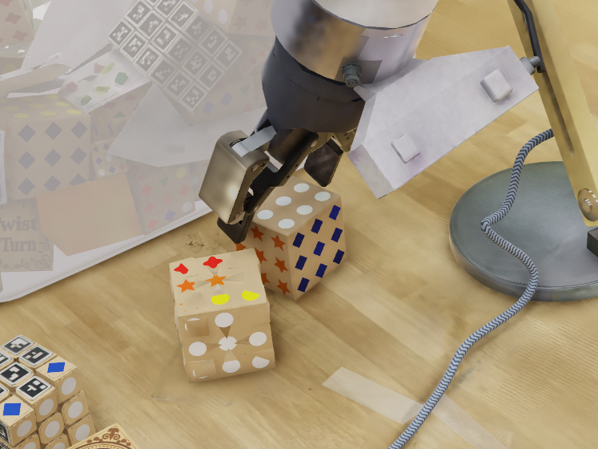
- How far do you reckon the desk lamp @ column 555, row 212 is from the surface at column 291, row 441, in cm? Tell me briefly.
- 26.7 centimetres or so.
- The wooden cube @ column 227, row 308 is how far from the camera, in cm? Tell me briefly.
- 92.1 centimetres, roughly.
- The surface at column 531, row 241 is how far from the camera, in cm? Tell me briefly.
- Approximately 101.6 centimetres.
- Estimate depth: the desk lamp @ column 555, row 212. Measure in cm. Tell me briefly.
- About 104.1 centimetres.
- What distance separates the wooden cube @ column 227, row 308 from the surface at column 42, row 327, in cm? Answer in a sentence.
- That's roughly 15.8 centimetres.
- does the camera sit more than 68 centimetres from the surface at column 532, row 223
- yes
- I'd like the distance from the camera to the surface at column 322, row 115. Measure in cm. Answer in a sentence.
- Its depth is about 88.6 centimetres.
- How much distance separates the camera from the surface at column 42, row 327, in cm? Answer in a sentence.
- That's 101.2 centimetres.
